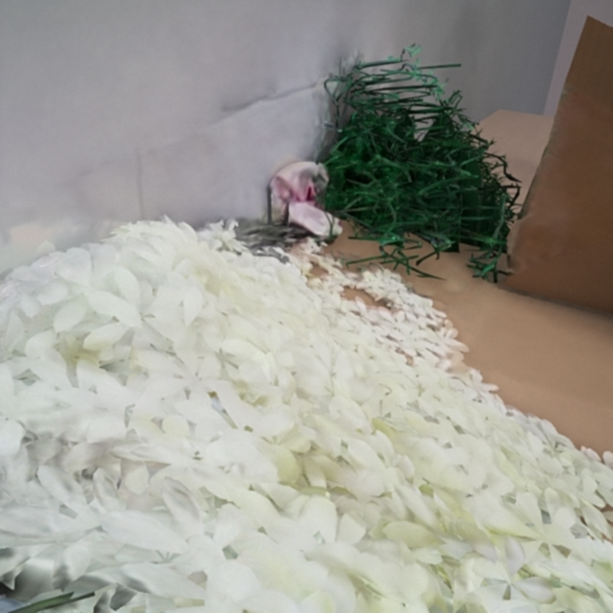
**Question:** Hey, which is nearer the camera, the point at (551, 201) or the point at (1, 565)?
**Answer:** I'd say the point at (1, 565).

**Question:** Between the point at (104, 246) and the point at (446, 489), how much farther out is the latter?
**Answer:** Depth difference is 3.3 cm.

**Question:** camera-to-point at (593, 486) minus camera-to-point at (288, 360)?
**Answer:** Around 6.1 cm deeper.

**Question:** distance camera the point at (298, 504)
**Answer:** I'd estimate 15.9 cm.

